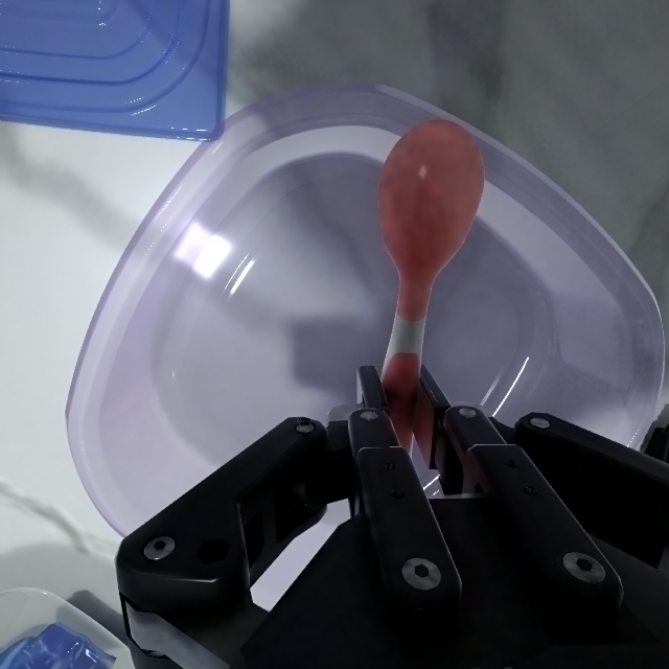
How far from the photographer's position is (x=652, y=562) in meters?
0.099

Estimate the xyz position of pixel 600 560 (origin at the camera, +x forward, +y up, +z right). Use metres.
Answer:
(0.070, -0.036, 0.042)

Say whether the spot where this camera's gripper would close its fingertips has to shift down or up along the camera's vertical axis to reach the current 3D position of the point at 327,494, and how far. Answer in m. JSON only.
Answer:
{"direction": "down", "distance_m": 0.022}

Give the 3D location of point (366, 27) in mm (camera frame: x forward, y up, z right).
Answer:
(145, 100, 10)

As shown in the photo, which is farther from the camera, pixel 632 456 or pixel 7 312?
pixel 7 312

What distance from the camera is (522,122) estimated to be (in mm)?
156

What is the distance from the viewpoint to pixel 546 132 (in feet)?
0.517

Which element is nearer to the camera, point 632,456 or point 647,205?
point 632,456

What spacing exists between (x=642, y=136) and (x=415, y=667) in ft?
0.601

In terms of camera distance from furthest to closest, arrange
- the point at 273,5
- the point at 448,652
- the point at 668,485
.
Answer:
1. the point at 273,5
2. the point at 668,485
3. the point at 448,652

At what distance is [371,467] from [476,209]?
0.066 m

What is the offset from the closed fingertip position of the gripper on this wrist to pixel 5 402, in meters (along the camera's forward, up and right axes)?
(0.009, -0.007, -0.154)

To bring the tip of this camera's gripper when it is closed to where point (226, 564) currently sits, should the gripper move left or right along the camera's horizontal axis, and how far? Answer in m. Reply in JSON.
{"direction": "left", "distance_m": 0.040}

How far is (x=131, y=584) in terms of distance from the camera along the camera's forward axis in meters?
0.075

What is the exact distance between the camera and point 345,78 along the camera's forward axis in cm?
14.9

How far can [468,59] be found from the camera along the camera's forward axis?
14.9 centimetres

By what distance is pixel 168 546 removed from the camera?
0.256 ft

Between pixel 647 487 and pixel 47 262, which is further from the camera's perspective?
pixel 47 262

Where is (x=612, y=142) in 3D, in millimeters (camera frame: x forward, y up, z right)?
(160, 69, 100)

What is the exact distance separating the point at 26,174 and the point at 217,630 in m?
0.157

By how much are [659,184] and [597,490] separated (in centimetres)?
12.2

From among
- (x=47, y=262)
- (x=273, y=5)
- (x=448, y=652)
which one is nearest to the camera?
(x=448, y=652)

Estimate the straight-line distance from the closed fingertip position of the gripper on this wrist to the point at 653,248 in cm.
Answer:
11.7

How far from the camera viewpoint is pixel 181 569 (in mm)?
74

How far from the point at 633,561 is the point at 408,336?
7.3cm

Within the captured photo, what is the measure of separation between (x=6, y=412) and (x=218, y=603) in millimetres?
156

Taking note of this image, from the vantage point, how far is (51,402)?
180mm
